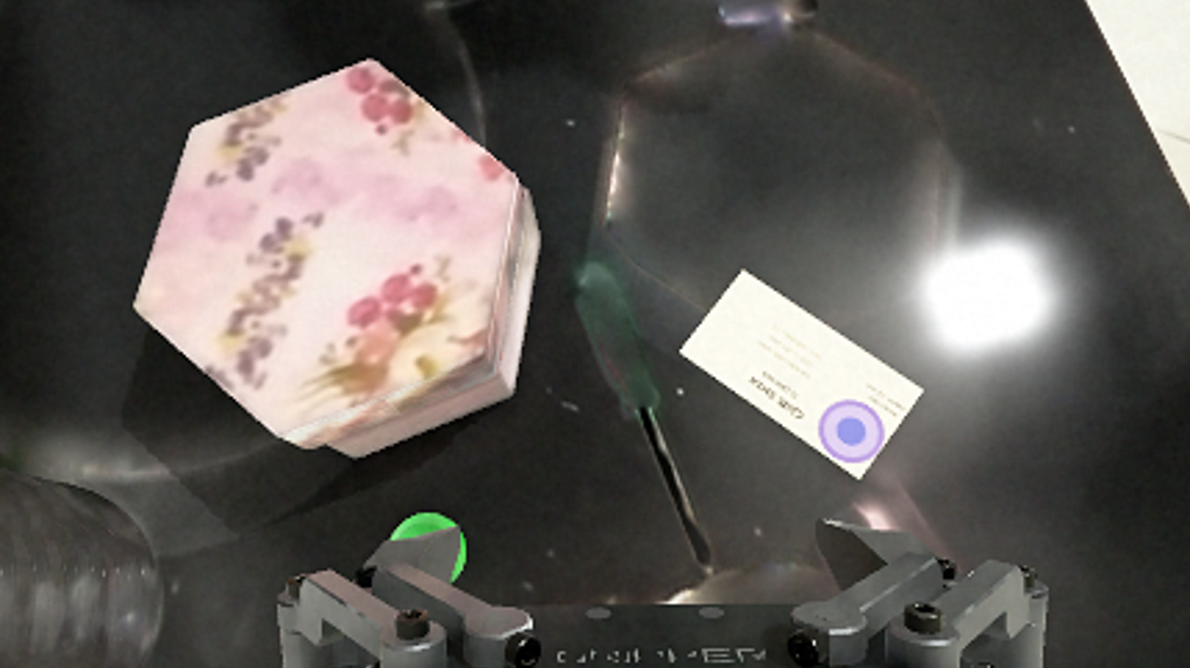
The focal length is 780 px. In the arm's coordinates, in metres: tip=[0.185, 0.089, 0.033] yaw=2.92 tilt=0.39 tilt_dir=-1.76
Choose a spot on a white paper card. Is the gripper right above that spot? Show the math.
White paper card: at (864, 414)
Spot straight below the gripper: (629, 535)
Error right in the picture ≈ 0.101 m
Error up in the picture ≈ 0.049 m
Picture right, in the arm's axes = (cos(yaw), sin(yaw)) = (cos(2.92), sin(2.92)) = (-0.976, 0.220)
Picture up, in the arm's axes = (-sin(yaw), cos(yaw)) = (-0.220, -0.976)
Move = error right * picture right + error up * picture up = 0.101 * (-0.976, 0.220) + 0.049 * (-0.220, -0.976) = (-0.109, -0.026) m
Goal = tip + move = (0.185, 0.089) + (-0.109, -0.026) = (0.076, 0.063) m
Length of the move = sqrt((-0.109)^2 + (-0.026)^2) = 0.112 m
Lined up (within 0.02 m)? 0.112 >= 0.02, so no
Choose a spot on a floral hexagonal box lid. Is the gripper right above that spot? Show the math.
Floral hexagonal box lid: at (284, 253)
Spot straight below the gripper: (629, 535)
Error right in the picture ≈ -0.127 m
Error up in the picture ≈ 0.103 m
Picture right, in the arm's axes = (cos(yaw), sin(yaw)) = (cos(2.92), sin(2.92)) = (-0.976, 0.220)
Picture up, in the arm's axes = (-sin(yaw), cos(yaw)) = (-0.220, -0.976)
Move = error right * picture right + error up * picture up = -0.127 * (-0.976, 0.220) + 0.103 * (-0.220, -0.976) = (0.101, -0.128) m
Goal = tip + move = (0.185, 0.089) + (0.101, -0.128) = (0.286, -0.039) m
Length of the move = sqrt(0.101^2 + (-0.128)^2) = 0.163 m
Lined up (within 0.02 m)? 0.163 >= 0.02, so no
